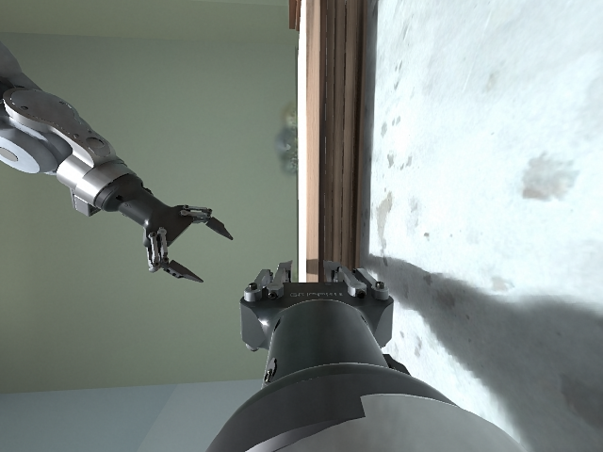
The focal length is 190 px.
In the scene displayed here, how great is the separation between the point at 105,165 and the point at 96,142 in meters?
0.030

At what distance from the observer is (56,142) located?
253 millimetres

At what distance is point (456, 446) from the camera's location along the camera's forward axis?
28 mm

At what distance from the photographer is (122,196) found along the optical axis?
288mm

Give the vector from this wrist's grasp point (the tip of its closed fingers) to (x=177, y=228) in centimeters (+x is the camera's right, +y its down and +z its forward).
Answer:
(-21.8, -3.9, 9.5)

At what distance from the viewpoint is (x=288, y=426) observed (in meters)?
0.032

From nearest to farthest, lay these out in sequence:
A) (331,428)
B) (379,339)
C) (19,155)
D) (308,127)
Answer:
(331,428)
(379,339)
(308,127)
(19,155)

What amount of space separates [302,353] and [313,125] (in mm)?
207

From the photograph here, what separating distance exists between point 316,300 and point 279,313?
22 millimetres

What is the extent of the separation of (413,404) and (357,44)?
1.189ft

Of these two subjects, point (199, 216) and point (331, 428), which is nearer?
point (331, 428)

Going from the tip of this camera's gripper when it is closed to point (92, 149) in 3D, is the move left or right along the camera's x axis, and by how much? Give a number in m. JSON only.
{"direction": "left", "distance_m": 0.285}

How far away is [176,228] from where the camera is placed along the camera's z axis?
32.9cm

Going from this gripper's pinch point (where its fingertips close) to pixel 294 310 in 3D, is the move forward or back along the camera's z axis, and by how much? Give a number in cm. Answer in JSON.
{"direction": "back", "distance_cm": 14.6}

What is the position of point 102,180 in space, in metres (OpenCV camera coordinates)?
(-0.277, -0.064, 0.271)

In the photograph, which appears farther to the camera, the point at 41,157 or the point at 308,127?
the point at 41,157

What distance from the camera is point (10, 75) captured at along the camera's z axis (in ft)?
0.798

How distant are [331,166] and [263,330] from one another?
235 mm

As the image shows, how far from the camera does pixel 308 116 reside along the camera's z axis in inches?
8.09

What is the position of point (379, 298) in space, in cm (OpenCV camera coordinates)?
(4.6, 4.3, 11.5)

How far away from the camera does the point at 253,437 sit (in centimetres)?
3.3

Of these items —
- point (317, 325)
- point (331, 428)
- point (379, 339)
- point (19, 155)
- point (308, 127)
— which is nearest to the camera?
point (331, 428)

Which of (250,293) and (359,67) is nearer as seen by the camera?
(250,293)

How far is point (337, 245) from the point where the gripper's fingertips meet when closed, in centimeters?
7.7

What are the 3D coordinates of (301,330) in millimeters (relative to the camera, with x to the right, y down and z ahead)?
(0, 39, 72)

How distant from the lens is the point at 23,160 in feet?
0.809

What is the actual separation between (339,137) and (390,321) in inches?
9.62
